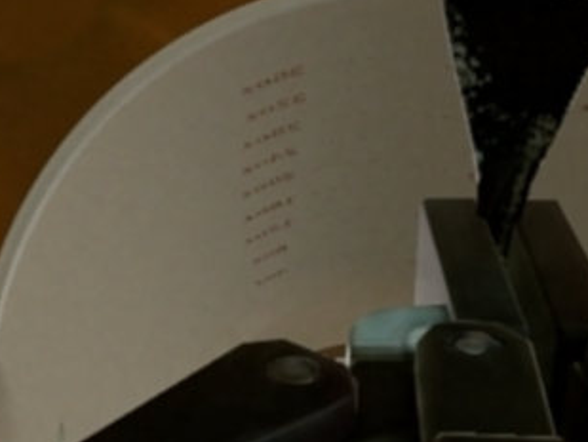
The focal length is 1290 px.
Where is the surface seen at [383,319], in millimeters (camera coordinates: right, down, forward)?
(10, 11, 142)

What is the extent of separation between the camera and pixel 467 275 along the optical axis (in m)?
0.147

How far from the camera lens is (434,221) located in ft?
0.525

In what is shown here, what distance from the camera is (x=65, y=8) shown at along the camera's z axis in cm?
32.6

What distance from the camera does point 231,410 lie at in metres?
0.115

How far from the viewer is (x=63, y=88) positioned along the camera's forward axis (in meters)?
0.319

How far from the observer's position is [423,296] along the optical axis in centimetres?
16.5

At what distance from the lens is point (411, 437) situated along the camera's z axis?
12.2 centimetres

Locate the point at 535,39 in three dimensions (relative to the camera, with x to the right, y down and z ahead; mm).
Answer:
(28, -21, 152)

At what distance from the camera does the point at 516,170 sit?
0.515ft

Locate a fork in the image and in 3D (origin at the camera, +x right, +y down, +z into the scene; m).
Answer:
(516, 75), at (0.026, -0.017, 0.153)
